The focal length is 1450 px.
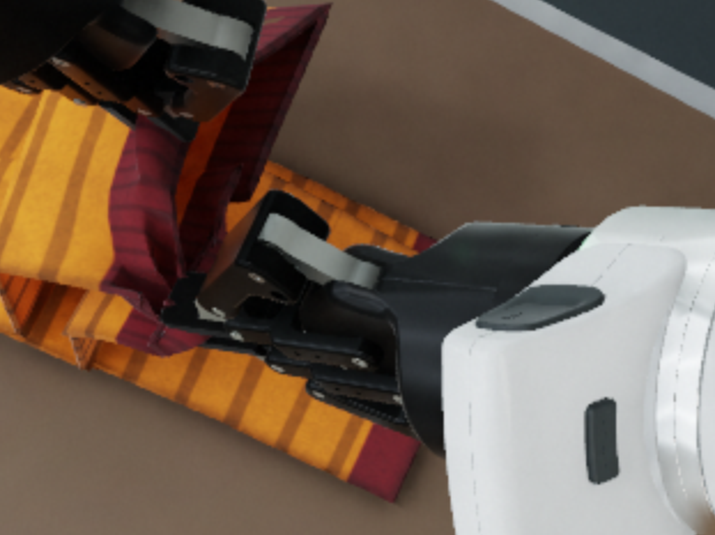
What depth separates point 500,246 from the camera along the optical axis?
419 millimetres

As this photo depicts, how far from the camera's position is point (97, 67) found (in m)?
0.43

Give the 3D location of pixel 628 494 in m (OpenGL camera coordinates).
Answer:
(0.068, -0.057, -0.364)

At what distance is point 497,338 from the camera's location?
1.116 ft

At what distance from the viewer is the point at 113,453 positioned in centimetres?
67.0

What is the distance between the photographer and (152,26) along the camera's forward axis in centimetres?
40.9

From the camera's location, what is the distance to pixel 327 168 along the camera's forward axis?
716 millimetres

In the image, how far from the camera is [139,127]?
19.93 inches

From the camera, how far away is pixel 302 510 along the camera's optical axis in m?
0.67

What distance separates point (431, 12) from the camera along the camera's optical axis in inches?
29.23

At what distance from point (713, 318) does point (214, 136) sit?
274 millimetres

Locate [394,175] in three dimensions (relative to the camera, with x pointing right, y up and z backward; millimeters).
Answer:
(18, 44, -719)

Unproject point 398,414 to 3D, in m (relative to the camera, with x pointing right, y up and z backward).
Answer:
(0.015, -0.052, -0.510)
